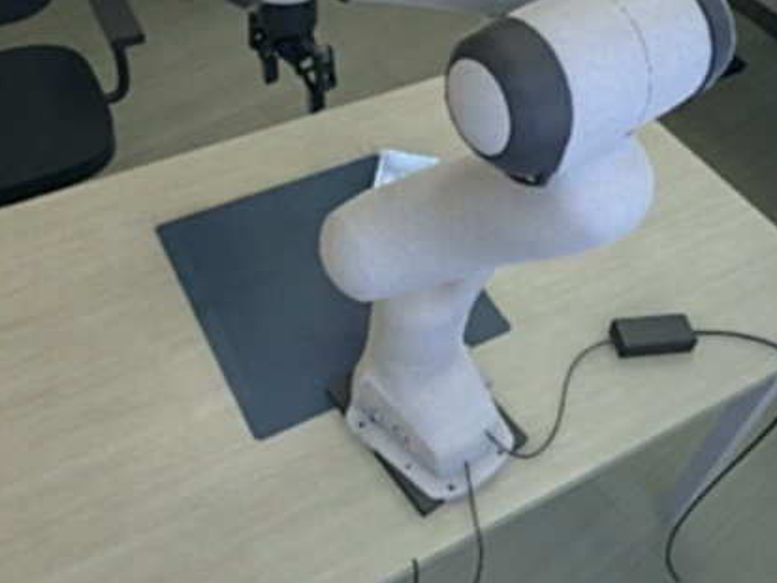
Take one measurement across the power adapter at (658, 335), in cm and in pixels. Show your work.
Actual size ~ 11.3 cm
Endpoints: (615, 339), (694, 332)
Apparent size = sqrt((694 - 615)**2 + (339 - 332)**2) = 79 px
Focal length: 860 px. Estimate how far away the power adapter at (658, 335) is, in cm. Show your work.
Depth = focal length * actual size / apparent size = 860 * 11.3 / 79 = 123.0 cm
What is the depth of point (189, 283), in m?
1.257
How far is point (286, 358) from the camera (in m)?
1.174
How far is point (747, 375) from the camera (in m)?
1.189
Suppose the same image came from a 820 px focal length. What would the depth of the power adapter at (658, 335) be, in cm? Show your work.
Depth = focal length * actual size / apparent size = 820 * 11.3 / 79 = 117.3 cm
